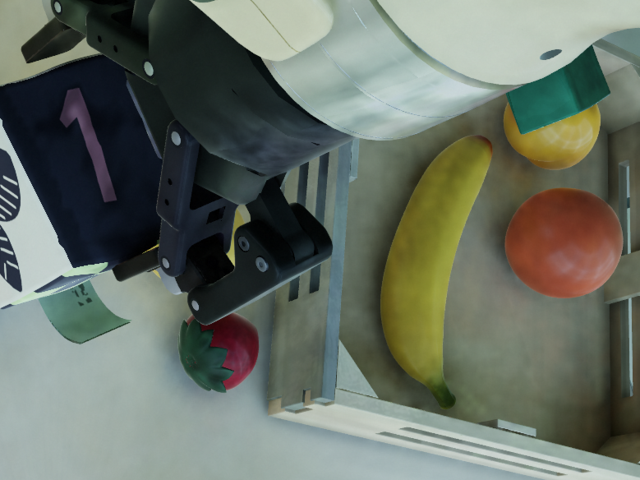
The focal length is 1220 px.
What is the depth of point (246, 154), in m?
0.374
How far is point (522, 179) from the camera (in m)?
0.835
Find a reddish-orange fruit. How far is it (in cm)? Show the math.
Location: (579, 237)
Edge pixels: (512, 216), (615, 267)
Size in pixels = √((615 − 512)² + (267 − 216)²) = 115 px
True size ≈ 7.1 cm
Depth = focal length × true size / size in pixels = 1220 × 7.1 / 115 = 75.3 cm
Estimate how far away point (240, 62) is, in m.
0.340
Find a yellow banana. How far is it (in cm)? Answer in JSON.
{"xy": [451, 186], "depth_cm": 74.6}
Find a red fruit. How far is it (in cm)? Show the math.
Location: (209, 366)
Edge pixels: (179, 355), (258, 350)
Size in pixels = √((258 − 179)² + (355 − 350)²) = 79 px
True size ≈ 4.2 cm
Depth = focal length × true size / size in pixels = 1220 × 4.2 / 79 = 64.9 cm
